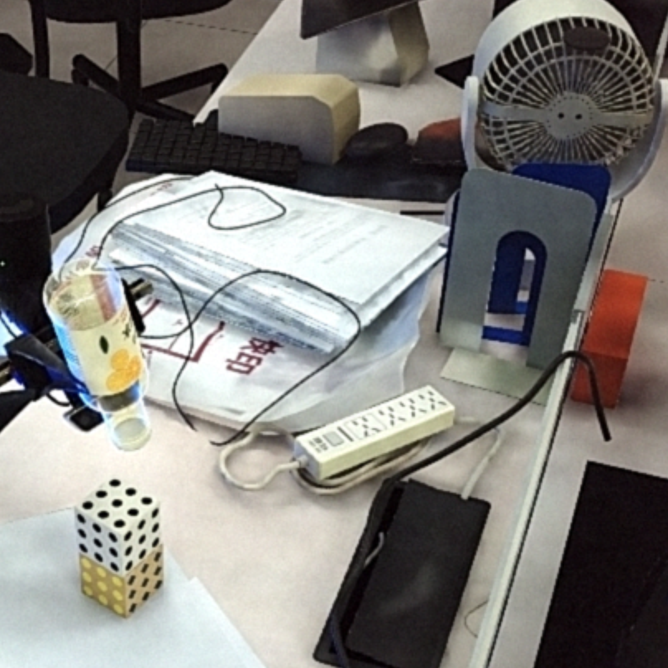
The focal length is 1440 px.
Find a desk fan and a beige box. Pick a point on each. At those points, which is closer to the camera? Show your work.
Desk fan: pixel (577, 53), depth ≈ 165.8 cm
Beige box: pixel (319, 131), depth ≈ 194.4 cm
Depths: 165.8 < 194.4
Closer: desk fan
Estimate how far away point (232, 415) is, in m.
1.556
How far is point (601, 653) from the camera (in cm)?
132.2
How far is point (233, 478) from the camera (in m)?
1.491
